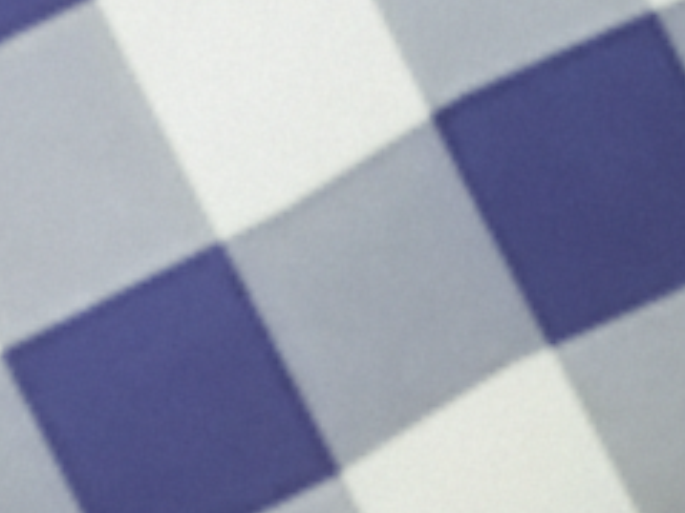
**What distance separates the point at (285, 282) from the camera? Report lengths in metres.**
Approximately 0.329 metres.

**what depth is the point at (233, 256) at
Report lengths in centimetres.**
It's 32.9 centimetres away.

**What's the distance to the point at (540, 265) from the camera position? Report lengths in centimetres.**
I'd say 33.1 centimetres.

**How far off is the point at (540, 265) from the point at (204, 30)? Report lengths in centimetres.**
They're about 6.8 centimetres apart.

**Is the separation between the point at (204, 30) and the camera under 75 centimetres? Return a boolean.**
True

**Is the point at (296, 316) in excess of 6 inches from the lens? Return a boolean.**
True

